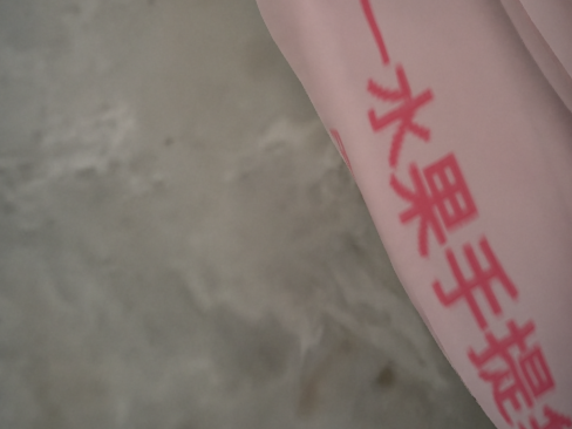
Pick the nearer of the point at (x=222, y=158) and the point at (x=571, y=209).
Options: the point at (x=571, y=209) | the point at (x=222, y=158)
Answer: the point at (x=571, y=209)
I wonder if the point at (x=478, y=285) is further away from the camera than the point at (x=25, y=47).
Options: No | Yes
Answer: No
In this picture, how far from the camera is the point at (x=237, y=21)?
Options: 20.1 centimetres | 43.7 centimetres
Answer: 20.1 centimetres
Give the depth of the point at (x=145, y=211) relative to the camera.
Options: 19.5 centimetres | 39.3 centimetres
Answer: 19.5 centimetres
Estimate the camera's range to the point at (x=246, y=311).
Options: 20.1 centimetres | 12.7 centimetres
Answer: 20.1 centimetres
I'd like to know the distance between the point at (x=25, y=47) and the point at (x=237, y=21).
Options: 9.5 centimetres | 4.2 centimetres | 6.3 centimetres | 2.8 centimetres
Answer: 4.2 centimetres
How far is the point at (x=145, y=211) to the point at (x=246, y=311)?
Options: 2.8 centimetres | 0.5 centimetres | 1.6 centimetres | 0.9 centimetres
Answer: 2.8 centimetres
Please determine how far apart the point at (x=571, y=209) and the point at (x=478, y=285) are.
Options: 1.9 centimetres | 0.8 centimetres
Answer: 1.9 centimetres
